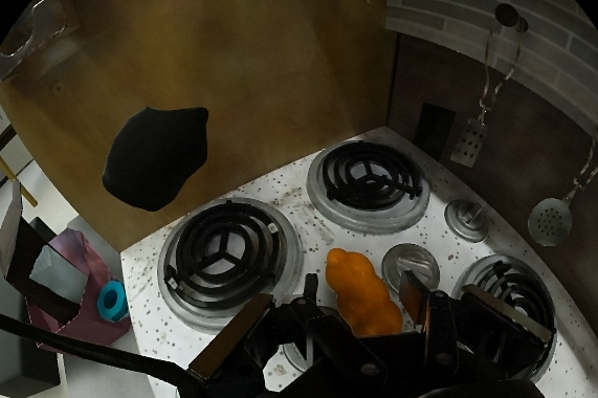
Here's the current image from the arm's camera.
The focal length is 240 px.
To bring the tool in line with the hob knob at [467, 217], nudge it right.
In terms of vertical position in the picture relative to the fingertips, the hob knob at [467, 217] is further up.
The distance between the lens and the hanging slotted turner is 15.2 cm.
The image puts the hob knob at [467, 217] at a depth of 19.9 cm.
